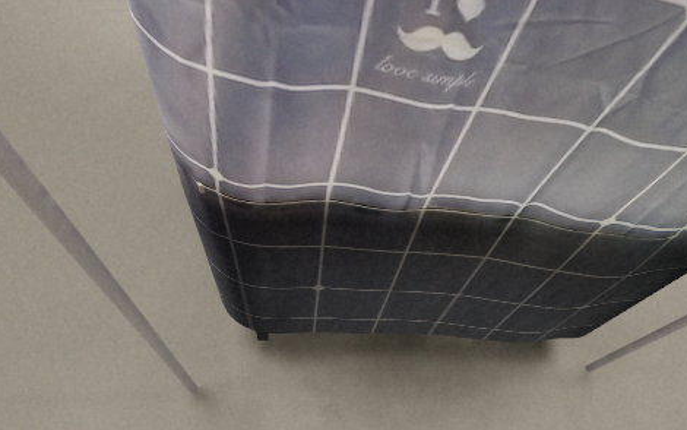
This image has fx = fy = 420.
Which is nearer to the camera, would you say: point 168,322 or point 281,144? Point 281,144
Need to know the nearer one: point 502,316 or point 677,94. Point 677,94
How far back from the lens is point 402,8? 40.4 centimeters
